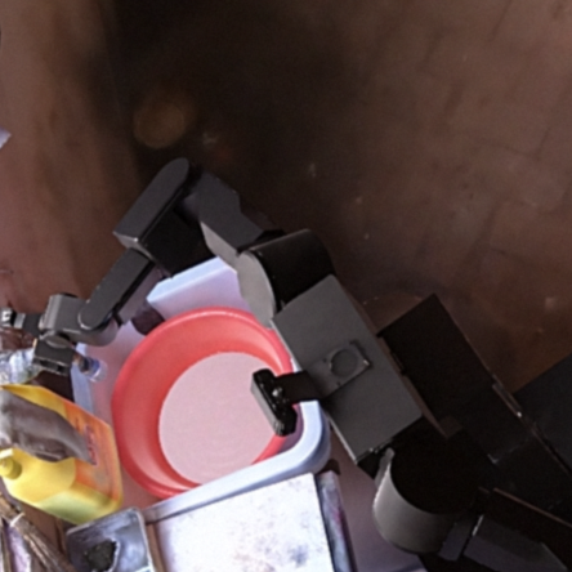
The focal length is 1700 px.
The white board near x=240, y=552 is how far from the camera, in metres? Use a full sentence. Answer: In camera coordinates, the white board near x=240, y=552 has a depth of 2.86 m.
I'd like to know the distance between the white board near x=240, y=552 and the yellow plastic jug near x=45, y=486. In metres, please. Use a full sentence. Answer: Between the white board near x=240, y=552 and the yellow plastic jug near x=45, y=486, the distance is 0.35 m.
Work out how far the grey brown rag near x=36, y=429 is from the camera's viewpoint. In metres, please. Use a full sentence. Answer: The grey brown rag near x=36, y=429 appears at a camera distance of 2.84 m.
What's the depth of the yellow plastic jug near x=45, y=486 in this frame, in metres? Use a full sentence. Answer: From the lens, the yellow plastic jug near x=45, y=486 is about 2.83 m away.
